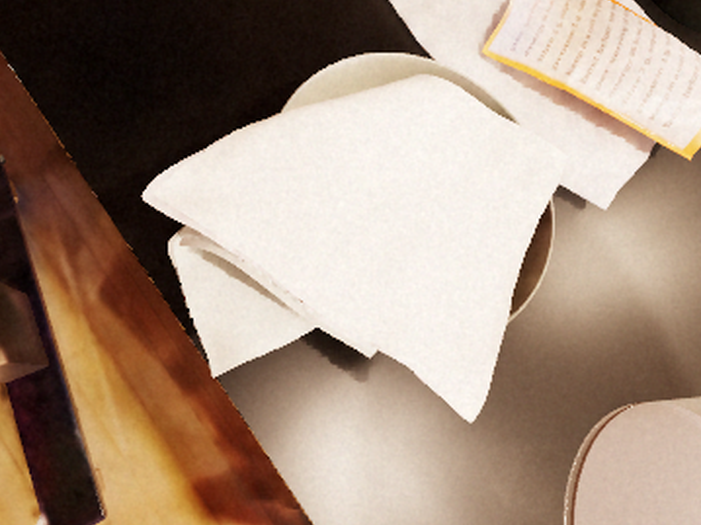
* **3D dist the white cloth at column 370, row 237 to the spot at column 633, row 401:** 0.242 metres
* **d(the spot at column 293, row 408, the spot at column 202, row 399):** 0.757 metres
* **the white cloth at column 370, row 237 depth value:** 0.205 metres
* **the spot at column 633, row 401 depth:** 0.324 metres
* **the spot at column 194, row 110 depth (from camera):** 0.280 metres
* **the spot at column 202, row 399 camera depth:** 0.958 metres
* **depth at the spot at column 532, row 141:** 0.262 metres
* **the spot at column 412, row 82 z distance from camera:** 0.252 metres
